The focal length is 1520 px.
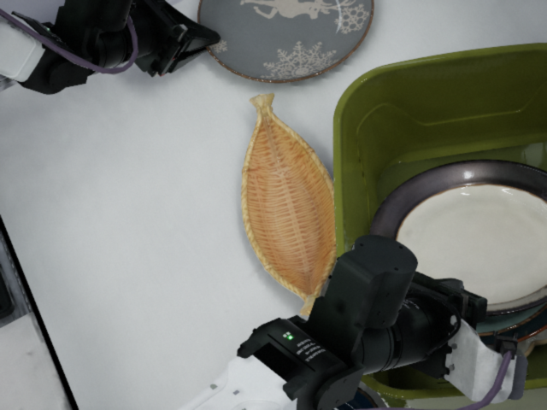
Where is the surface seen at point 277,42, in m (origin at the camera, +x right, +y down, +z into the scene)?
(0.005, -0.198, 1.847)

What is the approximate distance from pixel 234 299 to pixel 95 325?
16.3 cm

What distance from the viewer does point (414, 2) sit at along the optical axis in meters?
1.851

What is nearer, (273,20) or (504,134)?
(504,134)

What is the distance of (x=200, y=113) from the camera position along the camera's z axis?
1839 millimetres

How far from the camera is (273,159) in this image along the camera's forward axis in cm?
176.3

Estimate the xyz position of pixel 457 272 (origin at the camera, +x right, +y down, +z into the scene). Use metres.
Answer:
(0.186, 0.069, 1.534)

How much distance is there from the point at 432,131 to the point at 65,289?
459 mm

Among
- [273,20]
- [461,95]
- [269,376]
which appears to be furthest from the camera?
[273,20]

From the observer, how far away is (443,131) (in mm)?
1690

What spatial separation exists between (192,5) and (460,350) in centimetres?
75.4

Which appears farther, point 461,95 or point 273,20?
point 273,20

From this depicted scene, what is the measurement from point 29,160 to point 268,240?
342 millimetres

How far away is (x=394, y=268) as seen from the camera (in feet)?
4.123

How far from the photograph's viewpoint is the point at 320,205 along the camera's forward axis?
172.6 centimetres

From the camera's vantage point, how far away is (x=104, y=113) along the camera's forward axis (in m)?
1.871

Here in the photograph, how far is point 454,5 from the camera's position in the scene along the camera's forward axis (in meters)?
1.835
